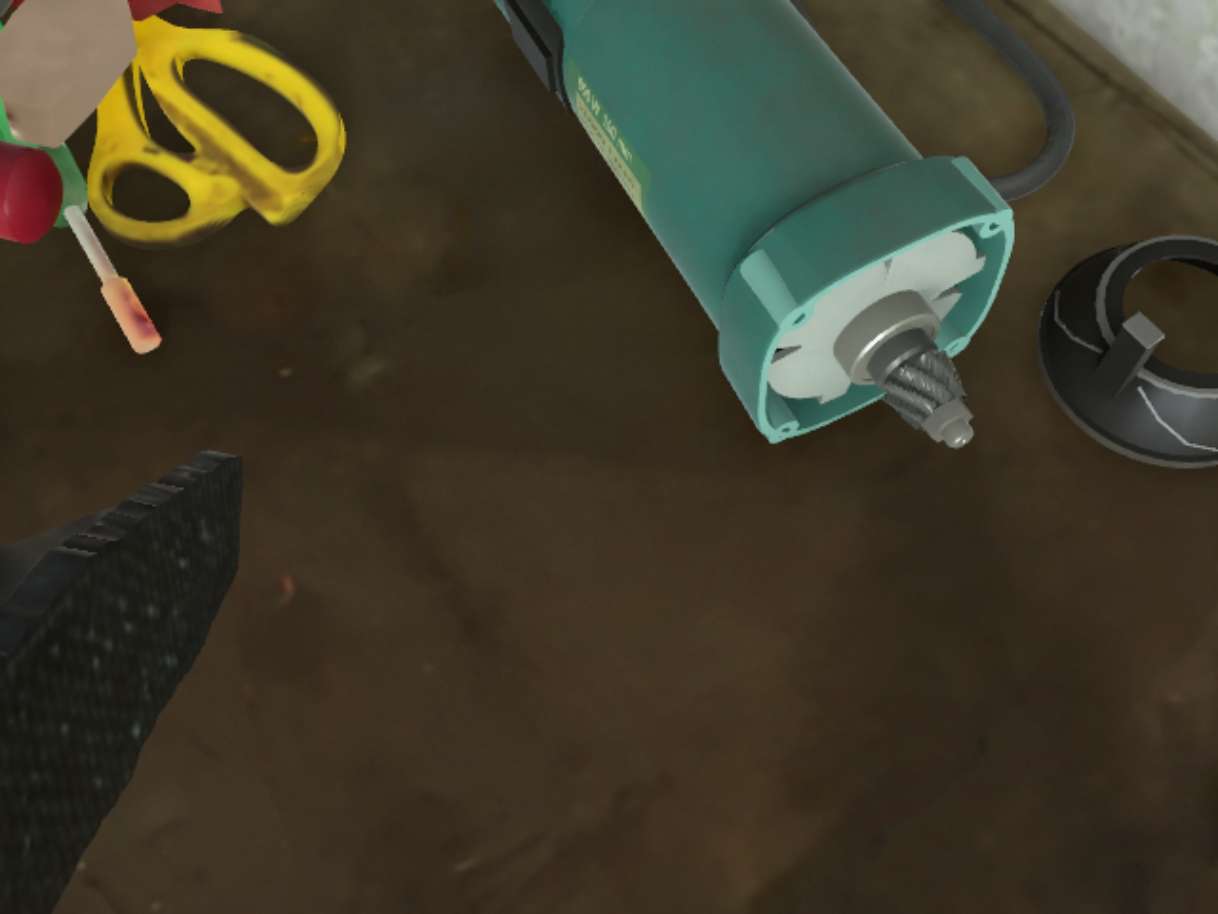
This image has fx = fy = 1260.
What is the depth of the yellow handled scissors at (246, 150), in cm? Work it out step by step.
Physical size ≈ 7.8 cm
Endpoints: (97, 122), (337, 167)
Apparent size = sqrt((337 - 97)^2 + (167 - 122)^2) = 244 px
Depth = focal length * physical size / apparent size = 1260 * 7.8 / 244 = 40.3 cm
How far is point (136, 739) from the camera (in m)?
0.099
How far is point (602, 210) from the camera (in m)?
0.378
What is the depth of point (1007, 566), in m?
0.326
